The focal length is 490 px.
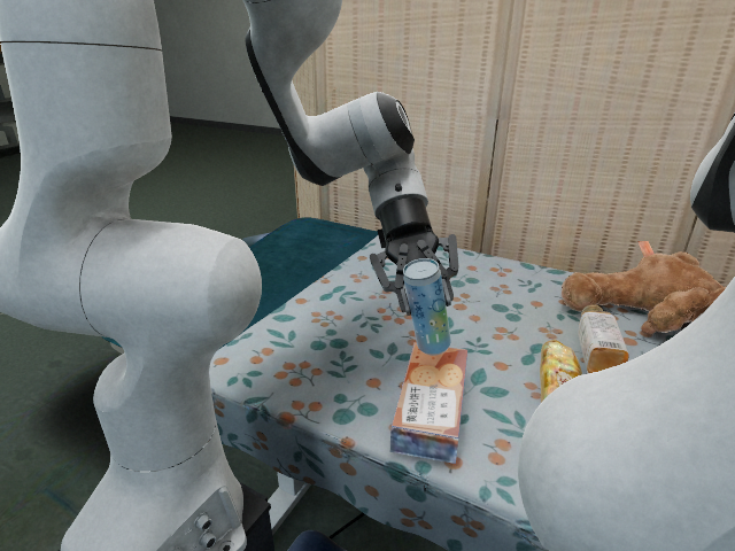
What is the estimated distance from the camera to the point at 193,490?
1.731ft

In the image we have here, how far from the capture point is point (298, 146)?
27.86 inches

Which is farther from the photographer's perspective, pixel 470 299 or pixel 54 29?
pixel 470 299

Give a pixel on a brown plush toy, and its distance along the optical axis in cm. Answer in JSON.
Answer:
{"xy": [689, 290], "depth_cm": 90.0}

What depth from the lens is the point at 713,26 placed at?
3.313ft

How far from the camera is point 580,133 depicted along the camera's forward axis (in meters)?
1.197

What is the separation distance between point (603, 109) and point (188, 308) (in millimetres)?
1111

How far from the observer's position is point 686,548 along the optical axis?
0.658ft

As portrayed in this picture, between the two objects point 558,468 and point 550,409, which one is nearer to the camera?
point 558,468

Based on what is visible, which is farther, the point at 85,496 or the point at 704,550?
the point at 85,496

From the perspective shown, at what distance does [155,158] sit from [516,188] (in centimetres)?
108.6

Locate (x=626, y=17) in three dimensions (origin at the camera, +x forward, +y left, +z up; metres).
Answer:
(1.063, -0.558, 0.555)

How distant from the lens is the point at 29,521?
142.2 cm

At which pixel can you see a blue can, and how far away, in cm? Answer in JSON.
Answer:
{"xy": [426, 289], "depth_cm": 68.7}

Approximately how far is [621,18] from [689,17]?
4.99 inches

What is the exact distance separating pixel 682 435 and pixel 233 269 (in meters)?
0.324

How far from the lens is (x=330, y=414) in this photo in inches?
30.10

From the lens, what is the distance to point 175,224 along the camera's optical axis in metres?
0.432

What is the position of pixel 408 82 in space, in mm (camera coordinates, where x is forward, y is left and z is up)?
(1279, -106, 502)
